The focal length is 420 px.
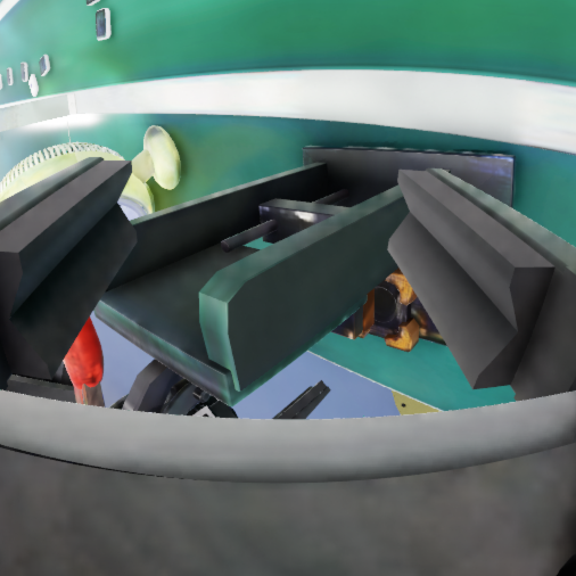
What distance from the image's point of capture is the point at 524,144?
0.795 ft

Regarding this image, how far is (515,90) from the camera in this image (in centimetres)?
23.0

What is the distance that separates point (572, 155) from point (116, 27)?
1.884ft

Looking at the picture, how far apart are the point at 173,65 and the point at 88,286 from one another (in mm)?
455

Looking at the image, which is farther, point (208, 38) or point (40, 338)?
point (208, 38)

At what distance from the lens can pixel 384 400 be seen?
1478 millimetres

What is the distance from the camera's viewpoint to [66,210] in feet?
0.198

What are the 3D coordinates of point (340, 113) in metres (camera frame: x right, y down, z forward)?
(0.045, -0.143, 0.325)

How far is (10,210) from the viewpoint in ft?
0.185

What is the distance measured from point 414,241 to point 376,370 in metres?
0.343

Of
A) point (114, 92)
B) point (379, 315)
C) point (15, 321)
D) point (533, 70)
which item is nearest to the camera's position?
point (15, 321)

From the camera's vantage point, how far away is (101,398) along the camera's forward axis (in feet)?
0.546

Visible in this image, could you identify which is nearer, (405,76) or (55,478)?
(55,478)

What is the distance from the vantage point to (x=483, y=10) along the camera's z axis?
21.8 cm

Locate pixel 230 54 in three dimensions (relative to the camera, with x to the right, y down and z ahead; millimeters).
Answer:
(-56, -234, 373)

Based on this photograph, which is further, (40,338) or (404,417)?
(40,338)

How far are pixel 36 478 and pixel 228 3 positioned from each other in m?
0.441

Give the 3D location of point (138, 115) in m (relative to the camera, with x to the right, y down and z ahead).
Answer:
(-0.206, -0.234, 0.516)

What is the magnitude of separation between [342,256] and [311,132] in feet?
0.695

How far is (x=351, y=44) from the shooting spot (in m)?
0.293

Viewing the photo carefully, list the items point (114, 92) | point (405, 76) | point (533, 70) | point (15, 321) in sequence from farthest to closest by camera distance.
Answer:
point (114, 92)
point (405, 76)
point (533, 70)
point (15, 321)

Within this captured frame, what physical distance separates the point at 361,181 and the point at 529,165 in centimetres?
13.4

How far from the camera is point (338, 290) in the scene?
0.608 ft
